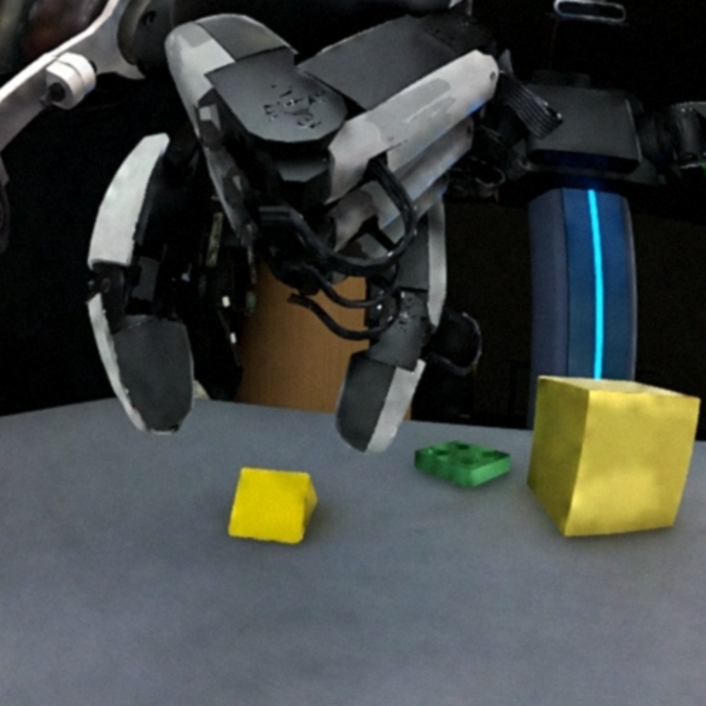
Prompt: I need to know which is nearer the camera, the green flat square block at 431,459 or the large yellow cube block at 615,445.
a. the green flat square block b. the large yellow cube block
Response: b

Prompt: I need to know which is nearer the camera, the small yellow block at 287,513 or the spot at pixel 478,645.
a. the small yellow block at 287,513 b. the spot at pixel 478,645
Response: b

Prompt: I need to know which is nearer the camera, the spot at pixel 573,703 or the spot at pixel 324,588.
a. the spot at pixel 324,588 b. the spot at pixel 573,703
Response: b

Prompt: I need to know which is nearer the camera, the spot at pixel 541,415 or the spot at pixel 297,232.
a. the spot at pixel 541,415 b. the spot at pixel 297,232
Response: b

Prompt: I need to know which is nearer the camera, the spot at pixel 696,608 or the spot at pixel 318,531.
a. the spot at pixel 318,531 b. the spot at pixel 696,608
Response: b

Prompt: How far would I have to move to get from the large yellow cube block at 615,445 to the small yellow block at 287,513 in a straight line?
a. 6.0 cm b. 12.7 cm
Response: b

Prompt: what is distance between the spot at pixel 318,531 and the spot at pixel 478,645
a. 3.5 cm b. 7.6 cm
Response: b

